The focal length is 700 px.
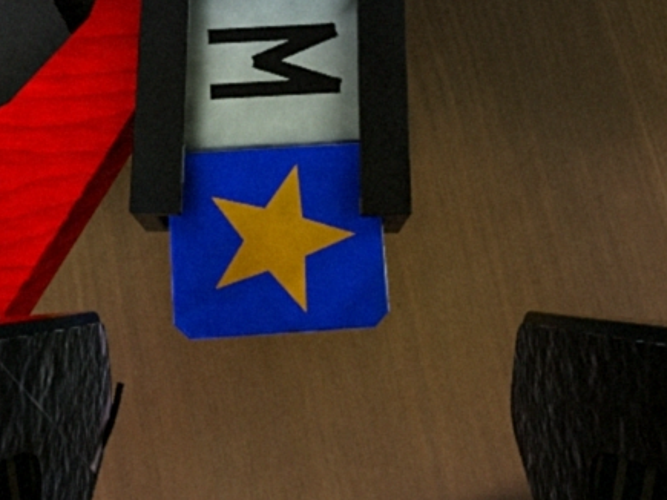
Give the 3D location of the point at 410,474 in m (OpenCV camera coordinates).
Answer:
(0.024, 0.071, 0.225)

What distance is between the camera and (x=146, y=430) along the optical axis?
0.222m

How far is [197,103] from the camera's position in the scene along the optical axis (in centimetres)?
11.5

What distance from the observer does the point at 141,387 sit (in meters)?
0.225

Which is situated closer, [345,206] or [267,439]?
[345,206]

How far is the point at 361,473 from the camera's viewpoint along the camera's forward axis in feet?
0.734

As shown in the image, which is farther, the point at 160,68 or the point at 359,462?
the point at 359,462

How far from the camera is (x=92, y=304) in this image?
22.9 cm

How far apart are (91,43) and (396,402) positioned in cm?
15.0

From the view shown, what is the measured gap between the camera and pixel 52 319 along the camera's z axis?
0.242 feet

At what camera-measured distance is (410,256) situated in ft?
0.784

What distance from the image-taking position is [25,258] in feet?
0.380

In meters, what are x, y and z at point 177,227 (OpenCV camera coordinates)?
(-0.025, -0.004, 0.110)

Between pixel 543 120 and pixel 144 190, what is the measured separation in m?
0.181

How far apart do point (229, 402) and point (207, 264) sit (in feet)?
0.411

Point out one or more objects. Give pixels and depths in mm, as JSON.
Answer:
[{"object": "blue star tile", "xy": [229, 241], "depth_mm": 111}]

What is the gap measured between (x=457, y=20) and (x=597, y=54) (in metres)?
0.052

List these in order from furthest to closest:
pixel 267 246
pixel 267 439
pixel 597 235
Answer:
pixel 597 235 > pixel 267 439 > pixel 267 246
